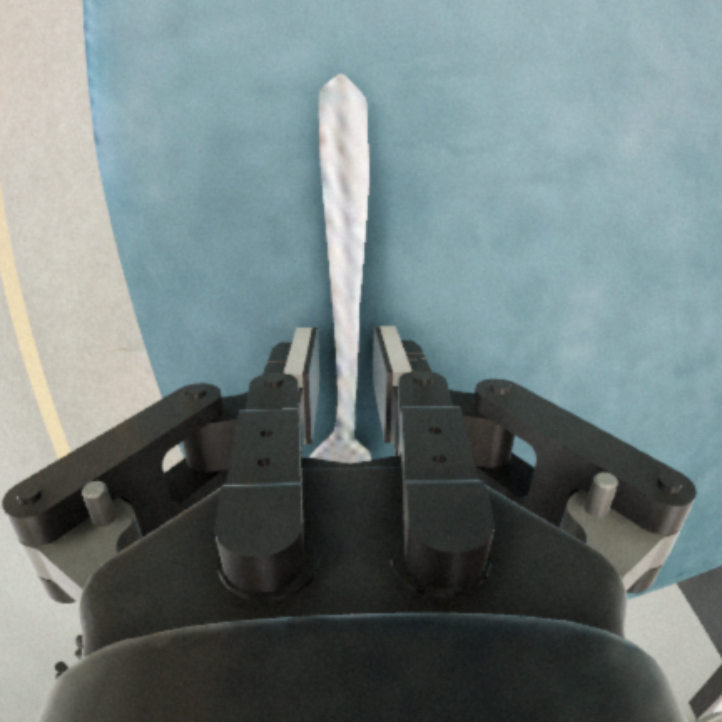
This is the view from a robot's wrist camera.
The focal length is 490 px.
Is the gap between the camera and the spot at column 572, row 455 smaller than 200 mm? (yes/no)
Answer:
Yes.
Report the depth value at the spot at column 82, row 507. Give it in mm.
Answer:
78 mm.
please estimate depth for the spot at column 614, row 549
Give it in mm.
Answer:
75 mm.
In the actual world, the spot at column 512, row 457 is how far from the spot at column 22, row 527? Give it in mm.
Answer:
112 mm.
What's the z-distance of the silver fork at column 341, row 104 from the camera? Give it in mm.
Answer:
131 mm.
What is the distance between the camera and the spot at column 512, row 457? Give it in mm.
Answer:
122 mm.
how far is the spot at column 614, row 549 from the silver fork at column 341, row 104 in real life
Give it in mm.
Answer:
134 mm.
